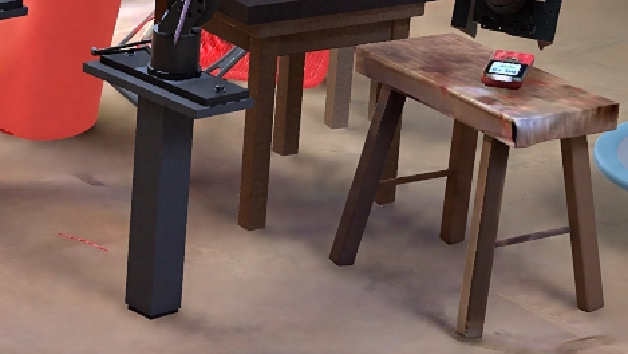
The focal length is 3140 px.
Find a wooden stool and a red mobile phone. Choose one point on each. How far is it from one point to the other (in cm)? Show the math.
Wooden stool: at (512, 120), depth ≈ 397.9 cm
Red mobile phone: at (508, 74), depth ≈ 409.4 cm
Offset across the image ≈ 5.6 cm
Depth offset = 409.4 - 397.9 = 11.5 cm
Total distance = √(offset across the image² + depth offset²) = √(5.6² + 11.5²) = 12.8 cm
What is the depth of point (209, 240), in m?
4.357
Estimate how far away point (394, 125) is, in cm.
421.5
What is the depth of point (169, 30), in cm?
394.9
